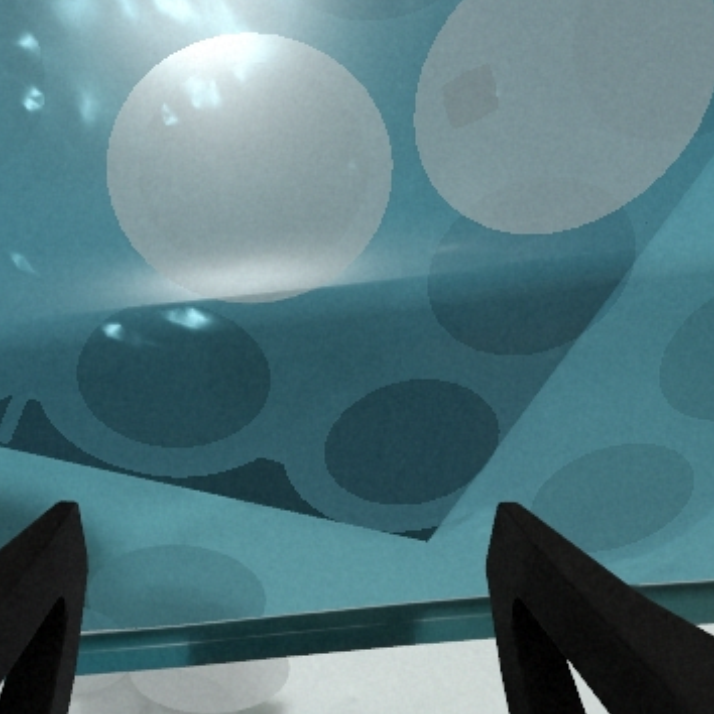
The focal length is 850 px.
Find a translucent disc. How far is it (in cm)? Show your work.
Pixel: (549, 109)
Edges: (418, 91), (713, 91)
Apparent size = 713 - 418 = 295 px
Real size ≈ 6.2 cm
Distance from the camera = focal length × real size / apparent size = 850 × 6.2 / 295 = 17.9 cm
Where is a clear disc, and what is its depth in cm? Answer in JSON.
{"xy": [174, 700], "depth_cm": 33.2}
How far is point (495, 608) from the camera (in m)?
0.13
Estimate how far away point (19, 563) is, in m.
0.10
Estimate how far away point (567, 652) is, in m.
0.10
